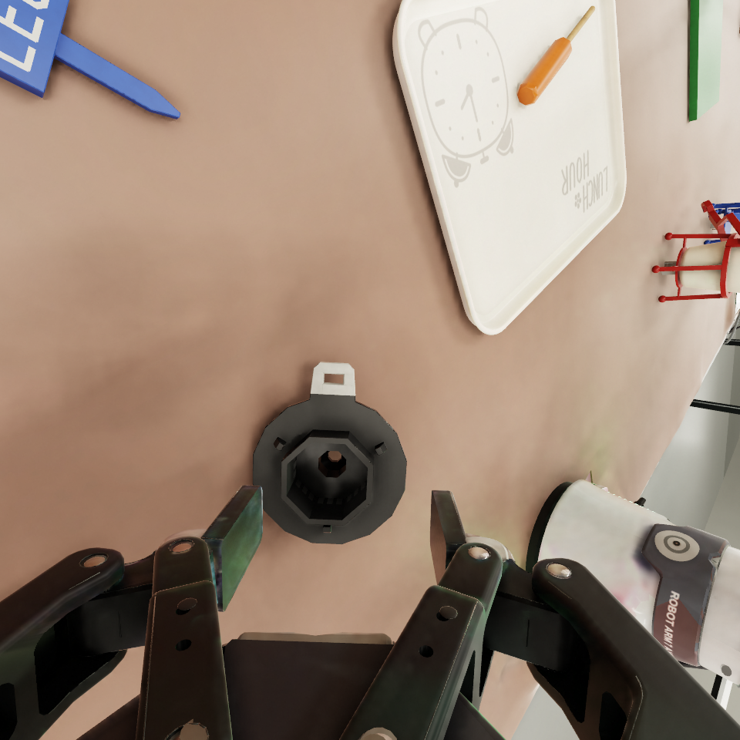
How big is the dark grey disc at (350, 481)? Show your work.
True span ~ 7.9 cm
Endpoints: (281, 412), (388, 519)
Span in pixels = sqrt((388 - 281)**2 + (519 - 412)**2) = 151 px
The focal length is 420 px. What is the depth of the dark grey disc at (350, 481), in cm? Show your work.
Distance from the camera = focal length * true span / span in pixels = 420 * 7.9 / 151 = 22.0 cm
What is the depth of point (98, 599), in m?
0.097
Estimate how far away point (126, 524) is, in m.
0.183
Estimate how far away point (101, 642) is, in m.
0.099
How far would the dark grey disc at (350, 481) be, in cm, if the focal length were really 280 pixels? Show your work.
Distance from the camera = focal length * true span / span in pixels = 280 * 7.9 / 151 = 14.6 cm
